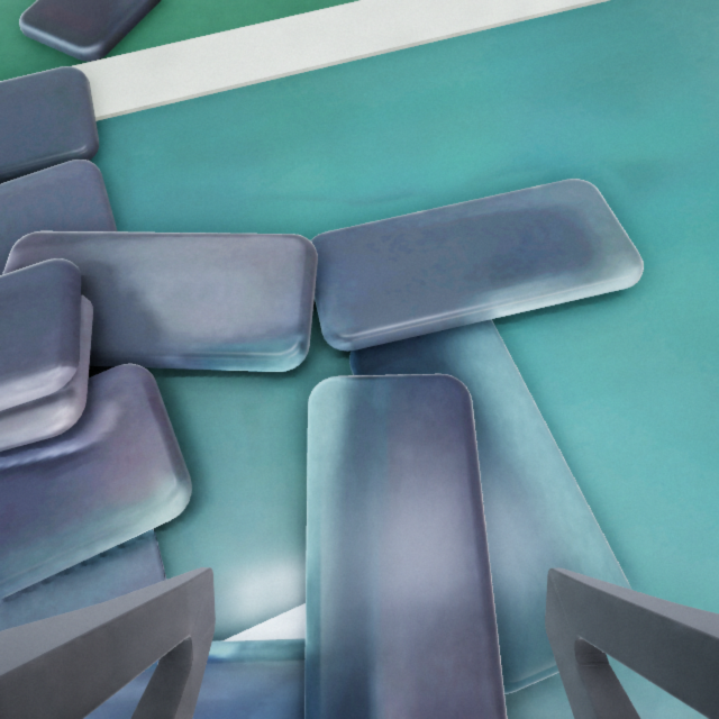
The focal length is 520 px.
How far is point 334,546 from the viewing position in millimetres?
154

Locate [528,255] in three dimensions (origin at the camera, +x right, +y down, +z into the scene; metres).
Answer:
(0.062, -0.038, 0.192)

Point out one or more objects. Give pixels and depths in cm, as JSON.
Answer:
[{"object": "dark rounded slab", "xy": [374, 545], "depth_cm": 15.4}, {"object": "white sheet", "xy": [289, 629], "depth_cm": 15.8}]

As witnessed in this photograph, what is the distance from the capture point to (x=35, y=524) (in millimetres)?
159

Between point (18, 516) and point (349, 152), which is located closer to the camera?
point (18, 516)

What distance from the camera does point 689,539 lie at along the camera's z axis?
0.165 metres

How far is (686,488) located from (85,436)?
195mm

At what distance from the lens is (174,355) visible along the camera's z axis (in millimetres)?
181

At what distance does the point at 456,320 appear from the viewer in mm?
184

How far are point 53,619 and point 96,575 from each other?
11.3cm

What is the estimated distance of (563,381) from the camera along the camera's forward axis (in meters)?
0.186

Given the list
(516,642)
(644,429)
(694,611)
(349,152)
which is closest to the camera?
(694,611)

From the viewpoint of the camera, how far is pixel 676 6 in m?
0.252

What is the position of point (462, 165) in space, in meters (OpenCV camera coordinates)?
(0.044, -0.082, 0.223)

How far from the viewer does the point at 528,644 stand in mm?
150

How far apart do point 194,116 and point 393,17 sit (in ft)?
0.356

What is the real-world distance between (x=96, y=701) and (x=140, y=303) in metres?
0.146

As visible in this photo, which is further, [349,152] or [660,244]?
[349,152]
